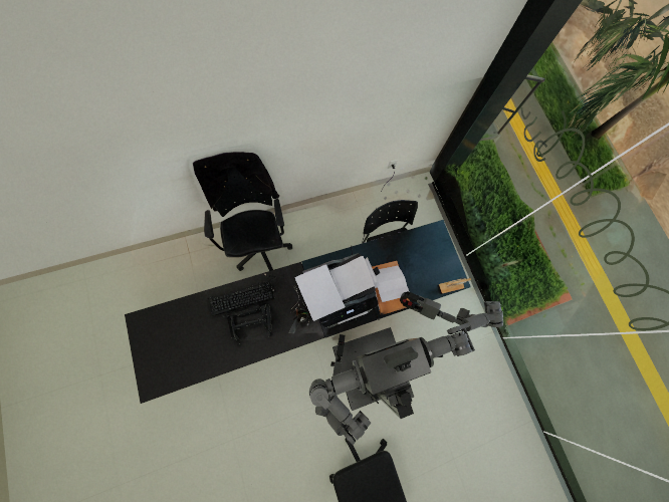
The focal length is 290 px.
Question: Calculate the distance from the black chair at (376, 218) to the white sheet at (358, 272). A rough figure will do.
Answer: About 2 ft

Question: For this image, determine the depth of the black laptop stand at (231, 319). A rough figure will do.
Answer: About 7 ft

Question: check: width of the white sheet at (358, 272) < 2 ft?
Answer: Yes

